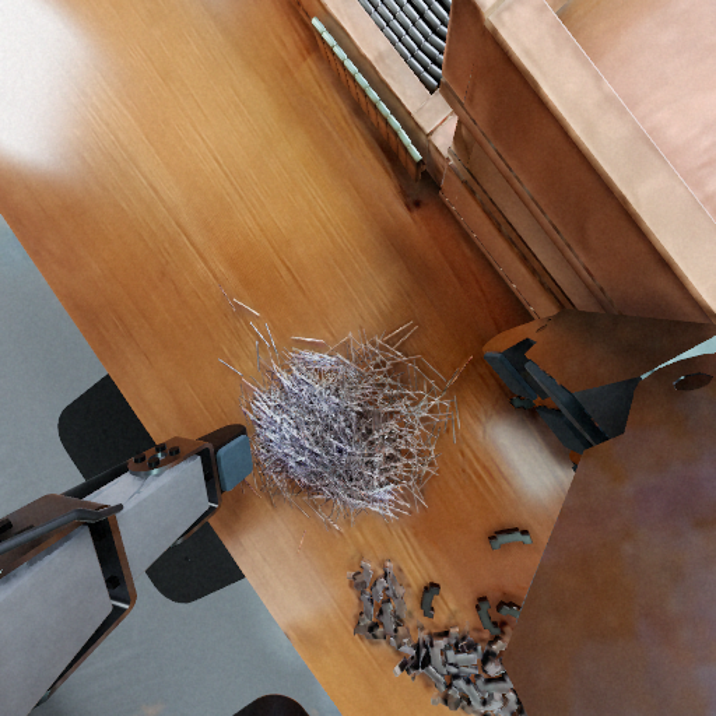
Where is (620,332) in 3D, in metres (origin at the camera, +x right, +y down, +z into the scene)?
(0.058, -0.006, 0.061)

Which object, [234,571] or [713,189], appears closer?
[713,189]

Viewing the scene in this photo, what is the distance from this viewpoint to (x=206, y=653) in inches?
48.44

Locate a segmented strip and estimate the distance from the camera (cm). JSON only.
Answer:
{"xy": [397, 141], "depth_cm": 12.7}

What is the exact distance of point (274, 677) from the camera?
3.865ft

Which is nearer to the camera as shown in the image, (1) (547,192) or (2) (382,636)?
(1) (547,192)

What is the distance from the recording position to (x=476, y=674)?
169mm

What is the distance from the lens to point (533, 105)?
0.059 metres

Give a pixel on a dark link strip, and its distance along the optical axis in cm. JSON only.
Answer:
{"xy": [413, 46], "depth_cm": 11.1}

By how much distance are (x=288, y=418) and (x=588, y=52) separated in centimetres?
18.0

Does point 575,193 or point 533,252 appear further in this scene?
point 533,252

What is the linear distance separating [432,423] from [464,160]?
120mm

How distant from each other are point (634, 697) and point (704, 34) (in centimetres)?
12.7

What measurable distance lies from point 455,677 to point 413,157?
0.288 m

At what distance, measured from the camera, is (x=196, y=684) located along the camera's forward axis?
126.6cm

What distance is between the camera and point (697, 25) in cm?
6.5

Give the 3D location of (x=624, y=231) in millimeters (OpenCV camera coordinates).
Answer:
(58, -28, 60)

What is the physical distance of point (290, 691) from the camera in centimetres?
117.3

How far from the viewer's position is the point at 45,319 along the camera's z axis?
1.144 m
